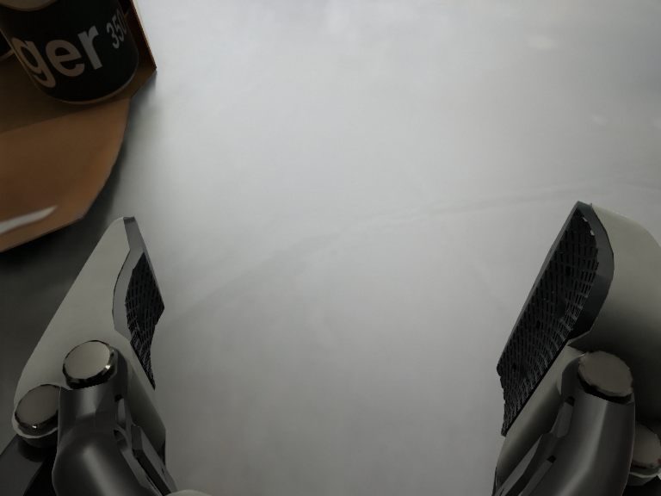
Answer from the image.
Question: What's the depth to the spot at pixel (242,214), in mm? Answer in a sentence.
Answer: From where the picture was taken, the spot at pixel (242,214) is about 237 mm away.

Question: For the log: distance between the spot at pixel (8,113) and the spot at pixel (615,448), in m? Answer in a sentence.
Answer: distance from the spot at pixel (8,113) to the spot at pixel (615,448) is roughly 0.306 m

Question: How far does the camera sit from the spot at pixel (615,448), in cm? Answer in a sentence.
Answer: From where the picture was taken, the spot at pixel (615,448) is about 6.7 cm away.

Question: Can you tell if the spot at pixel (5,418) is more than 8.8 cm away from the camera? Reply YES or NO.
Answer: YES.

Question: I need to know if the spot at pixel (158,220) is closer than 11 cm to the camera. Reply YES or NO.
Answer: NO.

